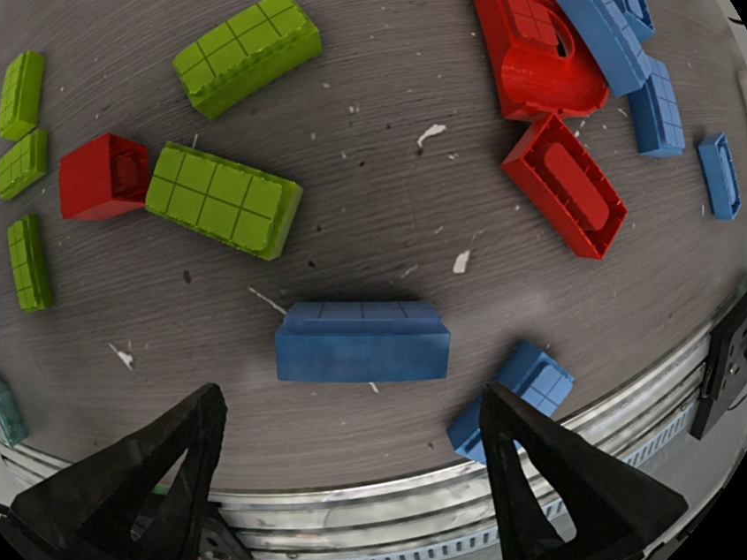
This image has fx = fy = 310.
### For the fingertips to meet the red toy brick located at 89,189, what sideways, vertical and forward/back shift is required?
11.8 cm left, 6.6 cm up, 4.1 cm forward

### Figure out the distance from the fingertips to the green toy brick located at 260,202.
7.9 cm

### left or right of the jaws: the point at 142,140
left

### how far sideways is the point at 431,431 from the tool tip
4.3 cm right

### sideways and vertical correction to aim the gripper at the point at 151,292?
10.4 cm left, 0.6 cm up

